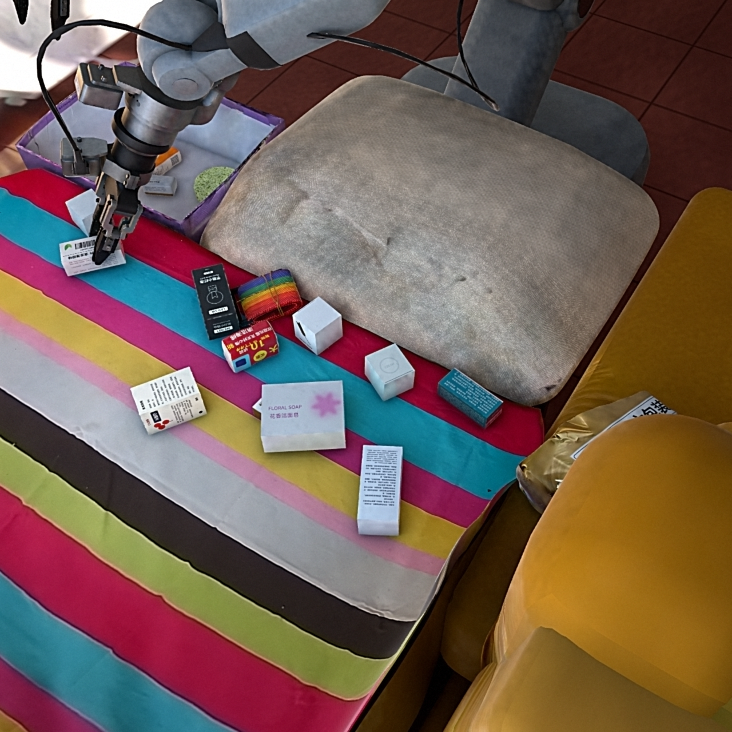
Input: Compared with the beige cushion seen at <529, 222>, is the long white box seen at <378, 510> closer to the camera?
a: No
b: Yes
Output: b
Input: Can you tell if the black box seen at <213, 287> is more than 0.4 m away from the camera?
a: No
b: Yes
Output: b
Input: Work out how far the large white box seen at <322, 405> is from the camera's viewpoint.
a: 0.901 m
b: 0.426 m
c: 0.201 m
Output: a
Input: At what distance from the camera does the spot at pixel <432, 546> appear?
a: 0.843 m
b: 1.189 m
c: 1.676 m
d: 2.364 m
Output: a
Input: distance camera the spot at pixel <534, 22>
a: 2.770 m
b: 1.506 m
Output: b
Input: depth from camera for the spot at pixel <158, 106>
a: 0.228 m
b: 0.894 m
c: 0.451 m
d: 1.772 m
Output: b
